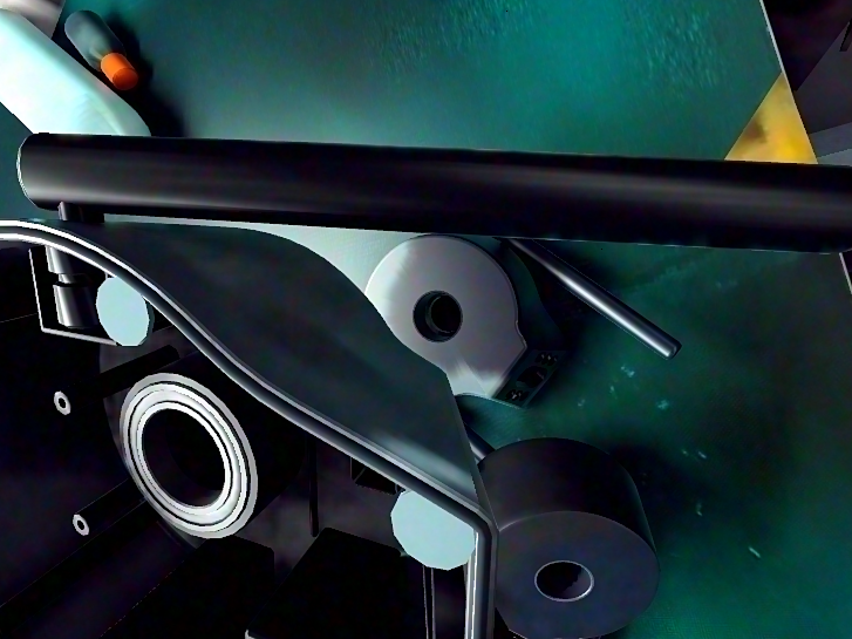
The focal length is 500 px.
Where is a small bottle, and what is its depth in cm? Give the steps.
Position in the image: (89, 42)
Opposite edges: (72, 13), (133, 87)
Size in the image = √((133 - 72)² + (87 - 13)²) = 96 px
Real size ≈ 9.1 cm
Distance = focal length × real size / size in the image = 500 × 9.1 / 96 = 47.4 cm
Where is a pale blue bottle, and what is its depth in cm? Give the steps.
Position in the image: (40, 104)
Opposite edges: (18, 118), (70, 56)
Size in the image = √((70 - 18)² + (118 - 56)²) = 81 px
Real size ≈ 8.0 cm
Distance = focal length × real size / size in the image = 500 × 8.0 / 81 = 49.4 cm
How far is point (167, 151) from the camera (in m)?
0.09
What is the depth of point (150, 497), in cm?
13.4
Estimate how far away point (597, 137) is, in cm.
35.7
